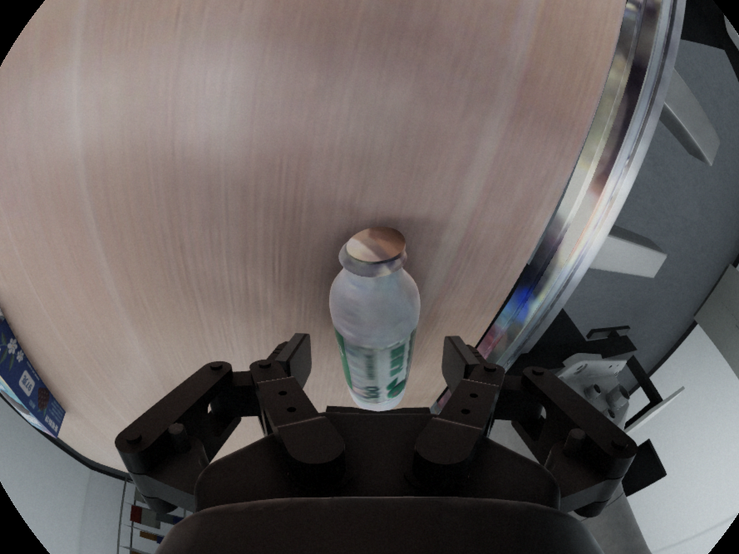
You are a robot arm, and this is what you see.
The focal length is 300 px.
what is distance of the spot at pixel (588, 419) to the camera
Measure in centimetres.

About 6.3 cm.

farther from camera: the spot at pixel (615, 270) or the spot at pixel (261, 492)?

The spot at pixel (615, 270).

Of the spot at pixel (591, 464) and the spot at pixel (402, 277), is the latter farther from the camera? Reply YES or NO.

YES.

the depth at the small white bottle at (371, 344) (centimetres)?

About 12.4 cm.

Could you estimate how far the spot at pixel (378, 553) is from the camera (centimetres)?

About 1.7 cm.

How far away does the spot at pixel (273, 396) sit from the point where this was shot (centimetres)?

About 7.5 cm.

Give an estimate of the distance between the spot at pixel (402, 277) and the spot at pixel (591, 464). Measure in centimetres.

About 9.5 cm.

